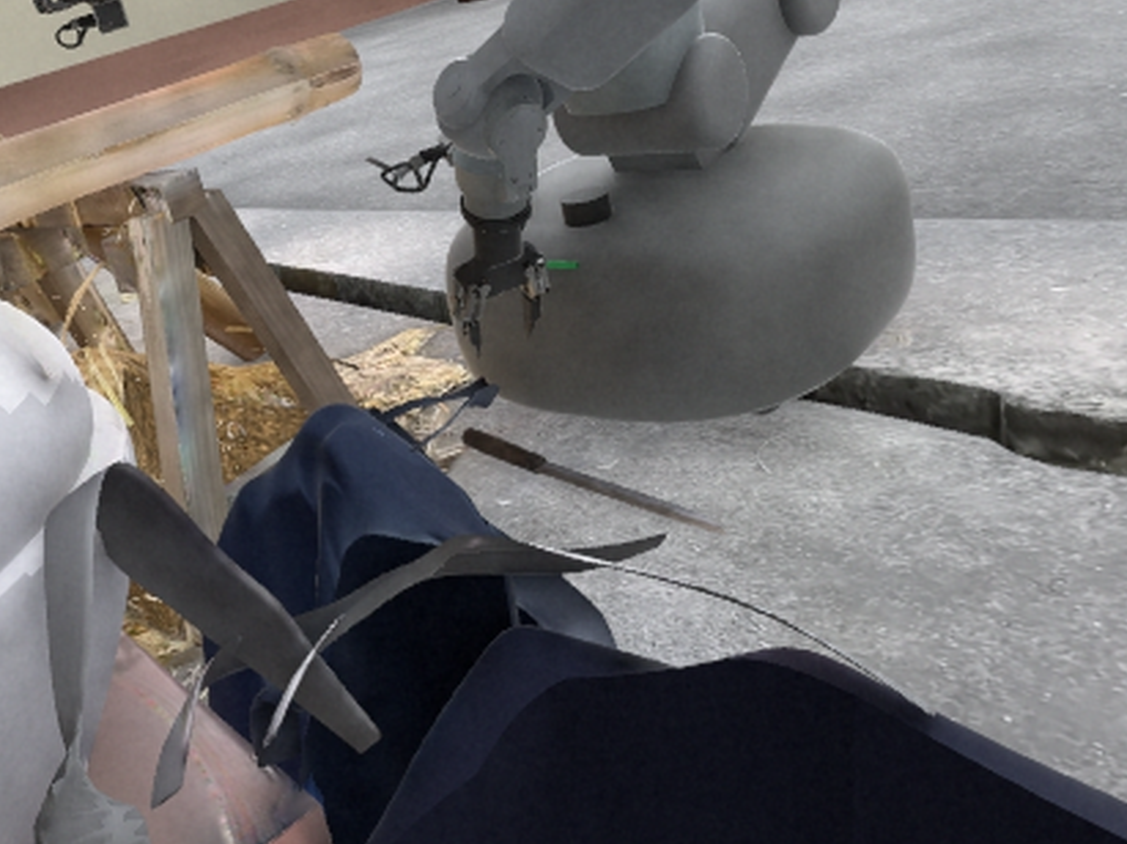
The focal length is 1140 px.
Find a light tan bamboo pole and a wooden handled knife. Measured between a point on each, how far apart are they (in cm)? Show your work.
Light tan bamboo pole: pixel (152, 119), depth ≈ 117.6 cm
Wooden handled knife: pixel (514, 450), depth ≈ 140.3 cm
Difference in the image plane ≈ 53.1 cm
Depth difference = 140.3 − 117.6 = 22.7 cm
Distance = √(difference in the image plane² + depth difference²) = √(53.1² + 22.7²) = 57.7 cm
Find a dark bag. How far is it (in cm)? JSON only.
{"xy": [777, 771], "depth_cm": 53.0}
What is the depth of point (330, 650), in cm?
57.6
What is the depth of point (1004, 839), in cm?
47.5
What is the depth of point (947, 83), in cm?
264.5
